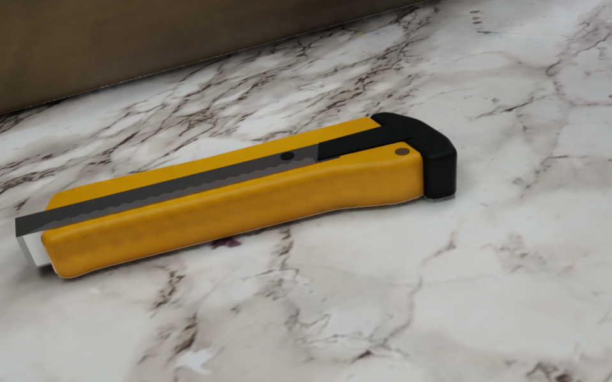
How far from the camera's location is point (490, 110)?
0.232 meters

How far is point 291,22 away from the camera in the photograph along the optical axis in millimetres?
326

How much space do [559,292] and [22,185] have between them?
19.0 centimetres

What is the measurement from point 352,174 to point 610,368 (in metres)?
0.083

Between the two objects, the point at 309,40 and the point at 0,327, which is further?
the point at 309,40

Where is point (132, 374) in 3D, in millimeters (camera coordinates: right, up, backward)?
(-41, -43, -141)

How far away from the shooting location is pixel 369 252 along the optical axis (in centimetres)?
16.8

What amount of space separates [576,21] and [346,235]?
0.203 meters

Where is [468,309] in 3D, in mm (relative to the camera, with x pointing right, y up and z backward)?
(39, -29, -145)

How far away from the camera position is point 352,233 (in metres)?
0.177

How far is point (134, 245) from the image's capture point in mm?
173

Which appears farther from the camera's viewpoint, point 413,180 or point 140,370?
point 413,180

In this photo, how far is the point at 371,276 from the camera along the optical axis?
0.160 metres

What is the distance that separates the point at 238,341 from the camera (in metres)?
0.146

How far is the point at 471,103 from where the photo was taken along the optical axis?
0.239 meters

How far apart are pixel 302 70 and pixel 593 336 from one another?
0.195 m

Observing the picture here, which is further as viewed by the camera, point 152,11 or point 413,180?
point 152,11
